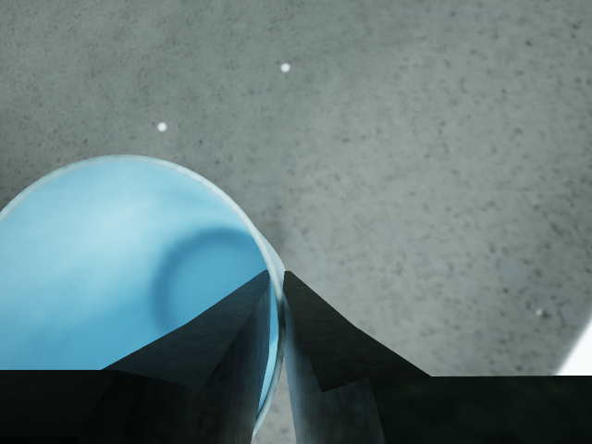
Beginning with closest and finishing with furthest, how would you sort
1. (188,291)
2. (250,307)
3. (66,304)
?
(250,307) < (66,304) < (188,291)

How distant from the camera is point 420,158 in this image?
203 mm

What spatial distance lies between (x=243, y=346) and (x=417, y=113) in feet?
0.559

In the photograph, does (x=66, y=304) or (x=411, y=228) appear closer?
(x=66, y=304)

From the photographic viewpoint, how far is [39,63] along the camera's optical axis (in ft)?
0.770

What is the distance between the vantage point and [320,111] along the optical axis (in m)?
0.212

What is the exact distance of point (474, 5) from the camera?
8.13 inches

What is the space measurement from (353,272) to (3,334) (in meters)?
0.143

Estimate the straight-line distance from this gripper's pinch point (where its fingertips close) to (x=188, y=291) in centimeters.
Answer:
7.8

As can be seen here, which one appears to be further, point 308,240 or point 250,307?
point 308,240

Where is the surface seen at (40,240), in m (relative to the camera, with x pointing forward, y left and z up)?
(0.110, 0.069, -0.005)

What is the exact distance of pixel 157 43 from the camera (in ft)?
0.743

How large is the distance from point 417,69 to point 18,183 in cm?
22.6

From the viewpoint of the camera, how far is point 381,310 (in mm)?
199

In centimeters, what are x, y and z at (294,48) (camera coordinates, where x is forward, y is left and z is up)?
(21.6, 0.1, 9.2)

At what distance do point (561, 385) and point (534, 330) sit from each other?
189 millimetres

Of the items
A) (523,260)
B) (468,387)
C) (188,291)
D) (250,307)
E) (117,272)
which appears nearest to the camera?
(468,387)

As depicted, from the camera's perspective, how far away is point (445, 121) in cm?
20.3

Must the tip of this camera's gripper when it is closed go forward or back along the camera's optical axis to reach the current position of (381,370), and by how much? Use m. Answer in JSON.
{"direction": "back", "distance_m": 0.053}

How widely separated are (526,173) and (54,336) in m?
0.206

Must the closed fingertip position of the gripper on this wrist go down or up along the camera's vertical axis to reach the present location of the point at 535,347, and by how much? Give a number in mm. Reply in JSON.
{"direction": "down", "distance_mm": 40}

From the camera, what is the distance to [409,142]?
0.205 meters

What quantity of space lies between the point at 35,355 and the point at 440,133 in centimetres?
18.9

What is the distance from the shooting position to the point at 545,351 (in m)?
0.188

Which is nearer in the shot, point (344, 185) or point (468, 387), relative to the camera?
point (468, 387)

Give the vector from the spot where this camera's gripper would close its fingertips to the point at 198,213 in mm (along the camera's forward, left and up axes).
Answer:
(39, 31, 22)

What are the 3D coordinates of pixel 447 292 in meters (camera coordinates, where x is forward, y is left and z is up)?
(0.196, -0.073, -0.034)
